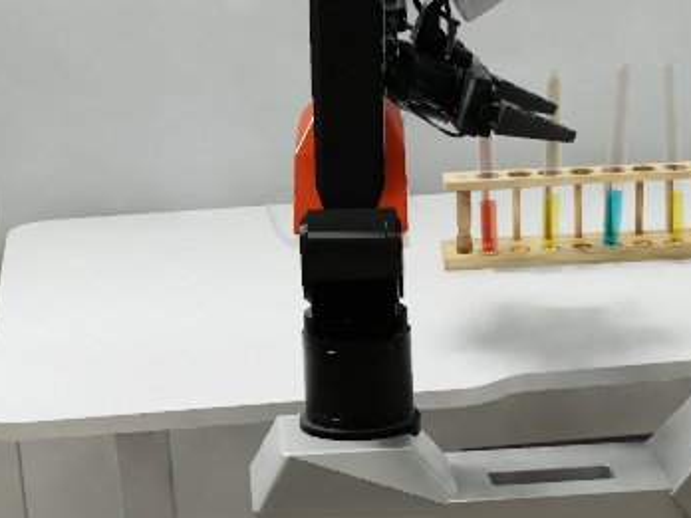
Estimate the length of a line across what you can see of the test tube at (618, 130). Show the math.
Real span ~ 10.1 cm
Edges: (616, 172), (624, 61)
Span in pixels = sqrt((624 - 616)**2 + (172 - 61)**2) = 111 px
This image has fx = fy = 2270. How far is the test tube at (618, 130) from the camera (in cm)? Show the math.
Distance = focal length * real span / span in pixels = 2270 * 10.1 / 111 = 206.5 cm
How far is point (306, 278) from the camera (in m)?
1.606
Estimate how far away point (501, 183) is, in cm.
208.3
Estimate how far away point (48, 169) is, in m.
2.299
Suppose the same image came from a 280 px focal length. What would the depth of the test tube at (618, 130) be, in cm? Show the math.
Distance = focal length * real span / span in pixels = 280 * 10.1 / 111 = 25.5 cm
